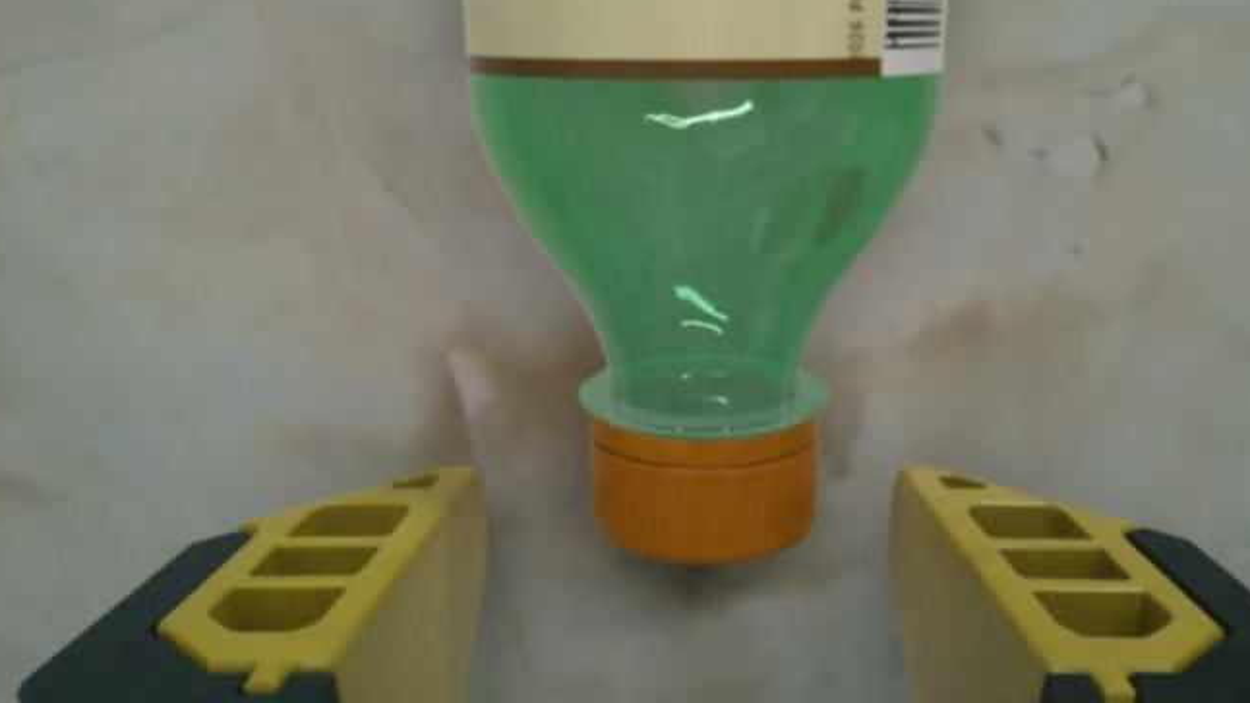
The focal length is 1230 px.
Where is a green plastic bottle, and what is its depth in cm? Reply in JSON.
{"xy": [718, 148], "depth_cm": 12.7}
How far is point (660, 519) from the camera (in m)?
0.149
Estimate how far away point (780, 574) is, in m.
0.193
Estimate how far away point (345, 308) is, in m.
0.187
